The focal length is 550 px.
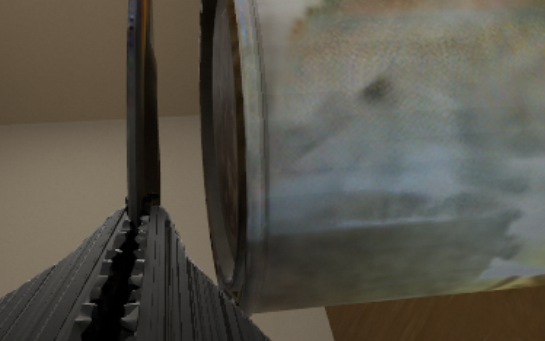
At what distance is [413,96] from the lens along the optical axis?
0.12m

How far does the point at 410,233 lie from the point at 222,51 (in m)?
0.08

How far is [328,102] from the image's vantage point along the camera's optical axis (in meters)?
0.12

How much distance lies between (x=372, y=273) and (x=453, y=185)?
2.7 cm

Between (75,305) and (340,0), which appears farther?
(340,0)

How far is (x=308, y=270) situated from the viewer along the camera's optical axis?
5.09 inches

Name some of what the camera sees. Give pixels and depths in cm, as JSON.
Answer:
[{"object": "cutting disc", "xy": [147, 75], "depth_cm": 13.2}]

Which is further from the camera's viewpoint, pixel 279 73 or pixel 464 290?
pixel 464 290

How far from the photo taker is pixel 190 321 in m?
0.07

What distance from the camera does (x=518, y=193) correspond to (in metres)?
0.13

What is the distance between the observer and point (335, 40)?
0.383 ft

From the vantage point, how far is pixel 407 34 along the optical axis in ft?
0.40

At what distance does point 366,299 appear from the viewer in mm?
151

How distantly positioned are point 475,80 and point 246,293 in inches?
2.64

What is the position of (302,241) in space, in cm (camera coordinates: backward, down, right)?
(-12.3, 1.5, 0.6)

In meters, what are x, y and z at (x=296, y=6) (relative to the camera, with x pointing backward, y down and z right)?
(-0.117, -0.035, 0.005)

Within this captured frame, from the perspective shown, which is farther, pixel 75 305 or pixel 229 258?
pixel 229 258
